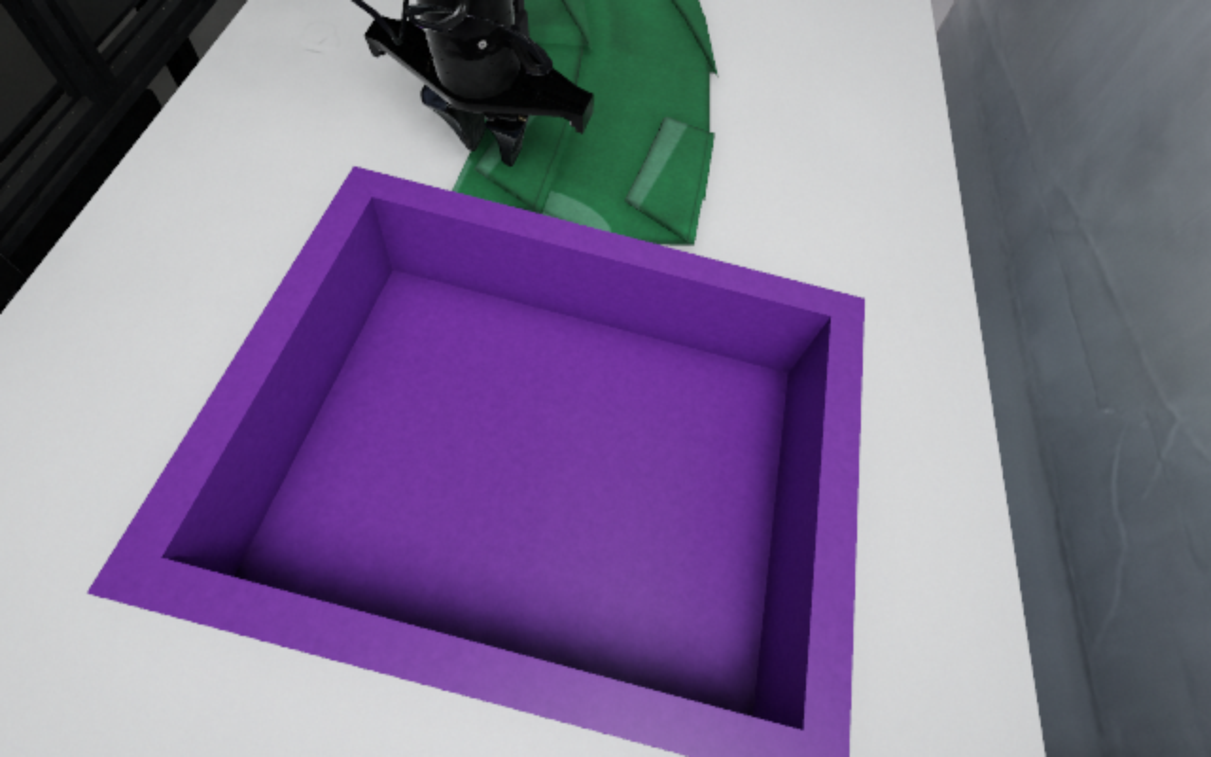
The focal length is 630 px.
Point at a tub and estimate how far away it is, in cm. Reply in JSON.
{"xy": [544, 398], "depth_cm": 43.6}
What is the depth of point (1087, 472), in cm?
69.0
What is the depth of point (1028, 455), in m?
0.78
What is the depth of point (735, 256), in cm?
52.4
